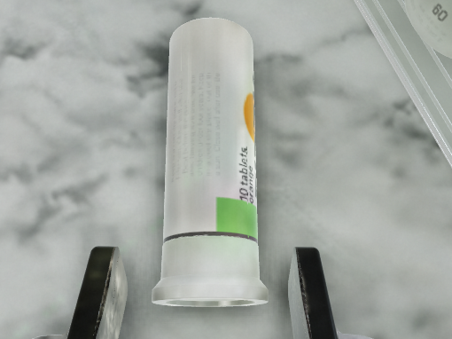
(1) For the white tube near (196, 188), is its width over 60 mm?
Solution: No.
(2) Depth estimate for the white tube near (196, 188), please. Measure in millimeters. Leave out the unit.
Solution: 133
